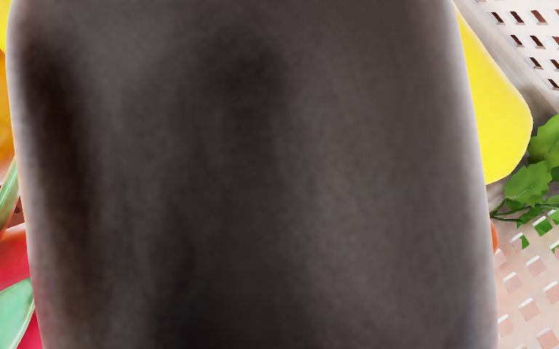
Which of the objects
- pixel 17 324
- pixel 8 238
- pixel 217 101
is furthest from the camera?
pixel 8 238

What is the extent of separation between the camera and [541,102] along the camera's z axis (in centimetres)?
23.8

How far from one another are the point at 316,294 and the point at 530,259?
0.21 metres

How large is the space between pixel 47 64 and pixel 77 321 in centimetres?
1.8

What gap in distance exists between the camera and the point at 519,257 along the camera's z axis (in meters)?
0.24

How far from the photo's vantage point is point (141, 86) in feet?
0.13

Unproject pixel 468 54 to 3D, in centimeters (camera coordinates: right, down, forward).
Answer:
(5.6, -3.6, 19.0)

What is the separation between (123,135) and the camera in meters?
0.04

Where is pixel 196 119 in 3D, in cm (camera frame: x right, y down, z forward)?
(-0.5, -0.3, 3.9)

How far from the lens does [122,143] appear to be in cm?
4.0

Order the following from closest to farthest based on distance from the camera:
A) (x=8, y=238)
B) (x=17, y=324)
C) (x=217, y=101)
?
(x=217, y=101) < (x=17, y=324) < (x=8, y=238)

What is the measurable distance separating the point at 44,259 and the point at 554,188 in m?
0.23

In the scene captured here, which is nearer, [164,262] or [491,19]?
[164,262]

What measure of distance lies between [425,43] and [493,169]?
17.7 centimetres

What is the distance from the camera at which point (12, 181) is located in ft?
0.61

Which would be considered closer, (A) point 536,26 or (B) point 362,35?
(B) point 362,35

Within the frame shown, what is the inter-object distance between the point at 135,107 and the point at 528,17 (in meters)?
0.18

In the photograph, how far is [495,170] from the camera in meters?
0.21

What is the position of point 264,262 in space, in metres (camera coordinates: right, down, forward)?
(-0.001, 0.006, 0.041)

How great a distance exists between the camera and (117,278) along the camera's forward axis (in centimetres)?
4.3

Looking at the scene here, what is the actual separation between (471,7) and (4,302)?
0.577 ft

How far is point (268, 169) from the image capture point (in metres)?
0.04

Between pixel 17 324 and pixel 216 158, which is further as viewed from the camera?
pixel 17 324
